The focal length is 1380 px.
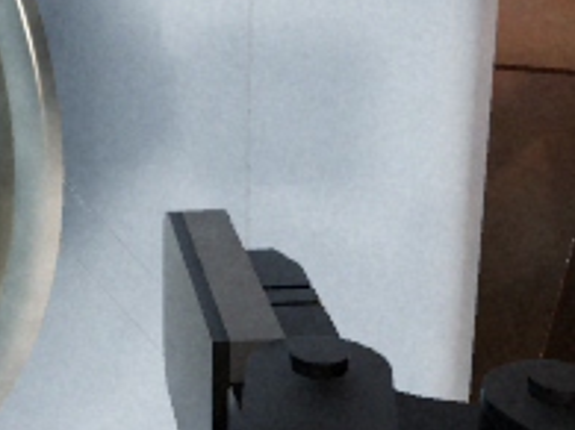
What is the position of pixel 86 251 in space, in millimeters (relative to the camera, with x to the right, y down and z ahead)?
(-35, 6, 238)

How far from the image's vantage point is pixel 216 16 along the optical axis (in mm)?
216

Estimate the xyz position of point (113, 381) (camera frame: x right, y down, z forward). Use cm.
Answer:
(-3.1, 3.0, 24.6)

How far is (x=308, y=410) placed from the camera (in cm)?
11.1

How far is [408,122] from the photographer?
0.215m

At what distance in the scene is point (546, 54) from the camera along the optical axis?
3.196ft

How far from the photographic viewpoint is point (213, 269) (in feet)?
0.456

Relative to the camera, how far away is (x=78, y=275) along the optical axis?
24.0 cm

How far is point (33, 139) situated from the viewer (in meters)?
0.195

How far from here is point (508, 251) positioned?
102.9 centimetres

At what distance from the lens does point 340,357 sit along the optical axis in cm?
11.6

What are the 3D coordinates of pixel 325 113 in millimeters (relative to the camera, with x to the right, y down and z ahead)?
(6, -16, 218)
